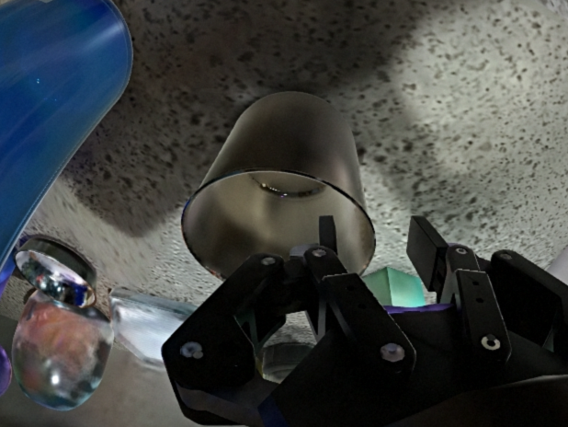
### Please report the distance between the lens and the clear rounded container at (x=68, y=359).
~0.347 metres

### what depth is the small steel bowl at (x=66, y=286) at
~0.370 metres

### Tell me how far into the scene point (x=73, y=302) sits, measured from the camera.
~0.364 metres

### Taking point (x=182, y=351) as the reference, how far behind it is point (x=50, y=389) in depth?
~0.246 metres

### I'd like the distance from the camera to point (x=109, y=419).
~0.466 metres

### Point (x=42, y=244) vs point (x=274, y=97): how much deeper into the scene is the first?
~0.113 metres

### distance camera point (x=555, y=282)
~0.090 metres

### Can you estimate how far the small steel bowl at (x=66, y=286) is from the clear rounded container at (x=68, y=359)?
~0.095 metres

